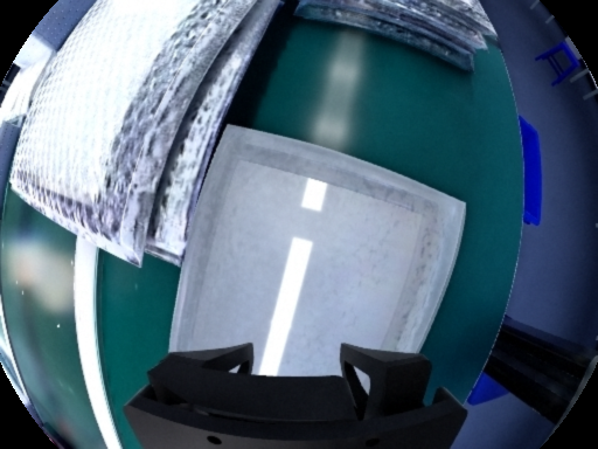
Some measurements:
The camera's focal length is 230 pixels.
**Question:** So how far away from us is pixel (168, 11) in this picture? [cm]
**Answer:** About 7.7 centimeters from the camera.

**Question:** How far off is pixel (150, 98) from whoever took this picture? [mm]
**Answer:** Roughly 81 millimeters.

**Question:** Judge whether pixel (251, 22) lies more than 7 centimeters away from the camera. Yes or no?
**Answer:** Yes.

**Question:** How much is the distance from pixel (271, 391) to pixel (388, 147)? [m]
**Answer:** Roughly 0.174 meters.

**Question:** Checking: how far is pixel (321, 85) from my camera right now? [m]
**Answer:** It's 0.167 meters away.

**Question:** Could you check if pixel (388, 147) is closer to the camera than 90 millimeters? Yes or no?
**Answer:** No.

